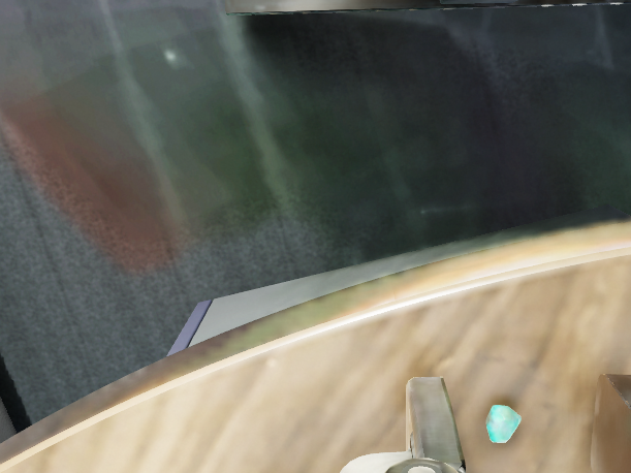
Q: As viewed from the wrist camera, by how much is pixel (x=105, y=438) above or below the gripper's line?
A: You need 7 mm down.
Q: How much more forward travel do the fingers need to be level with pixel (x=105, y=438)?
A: Approximately 9 mm.
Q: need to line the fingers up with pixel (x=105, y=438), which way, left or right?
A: Left, no doubt.
